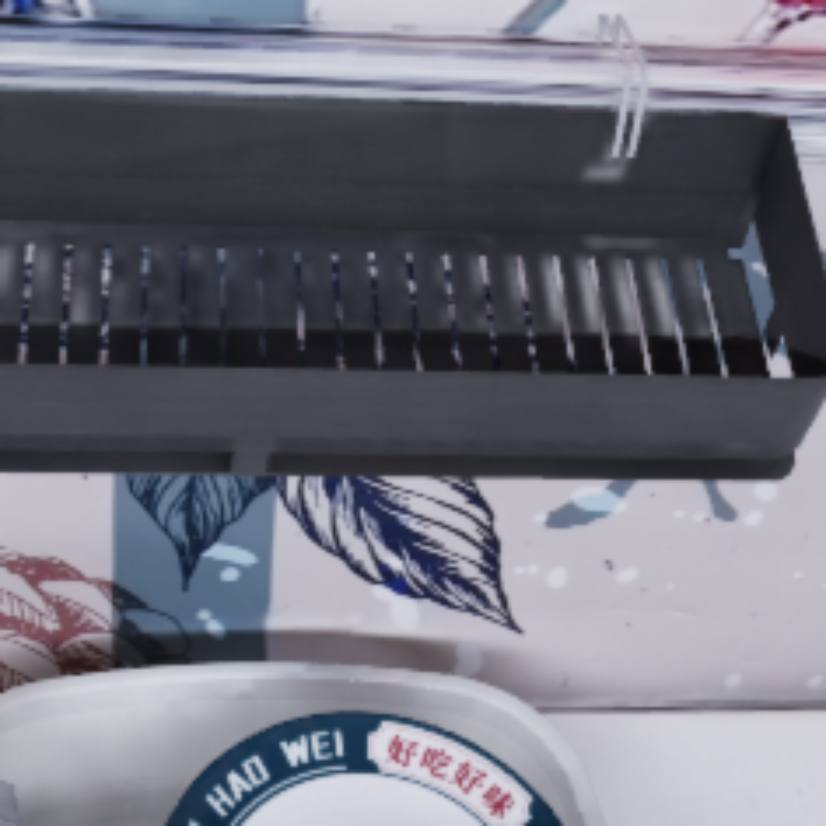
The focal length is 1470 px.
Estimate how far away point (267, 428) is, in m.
0.490
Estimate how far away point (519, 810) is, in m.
0.624
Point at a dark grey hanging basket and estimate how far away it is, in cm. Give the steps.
Location: (103, 421)
Edges: (237, 475), (248, 98)
Apparent span = sqrt((248 - 237)^2 + (475 - 98)^2) = 377 px
True span ≈ 13.6 cm
Depth = focal length * true span / apparent span = 1470 * 13.6 / 377 = 53.0 cm
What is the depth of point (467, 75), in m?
0.543
